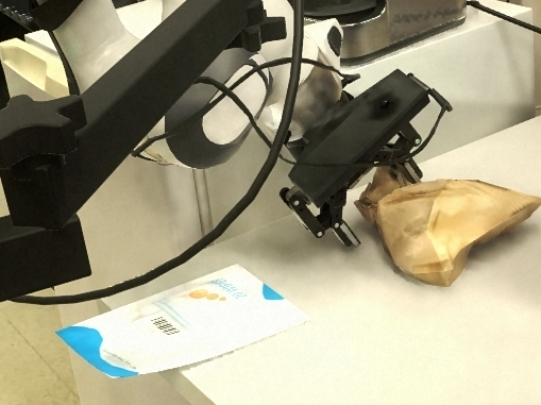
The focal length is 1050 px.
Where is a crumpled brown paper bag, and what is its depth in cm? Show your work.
Position in the image: (409, 216)
Endpoints: (434, 285), (454, 179)
Size in the image = √((454 - 434)² + (285 - 179)²) = 108 px
Physical size ≈ 10.8 cm
Depth = focal length · physical size / size in the image = 1050 · 10.8 / 108 = 105.0 cm
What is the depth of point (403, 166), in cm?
104.2
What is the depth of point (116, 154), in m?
0.428
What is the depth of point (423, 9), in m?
1.181
